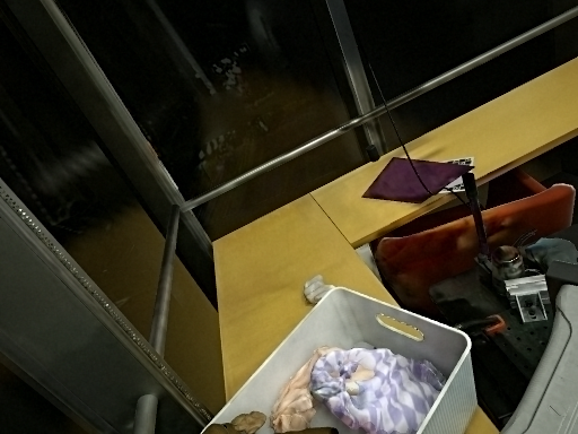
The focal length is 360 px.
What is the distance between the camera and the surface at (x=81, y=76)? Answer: 129.1 centimeters.
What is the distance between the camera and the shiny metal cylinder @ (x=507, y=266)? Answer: 70.7 centimeters.
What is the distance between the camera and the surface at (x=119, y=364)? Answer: 64.7 centimeters.
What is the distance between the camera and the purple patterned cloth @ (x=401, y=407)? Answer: 59.0 centimeters.
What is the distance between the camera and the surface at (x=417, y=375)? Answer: 66.0 centimeters.
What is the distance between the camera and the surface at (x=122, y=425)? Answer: 70.7 centimeters.
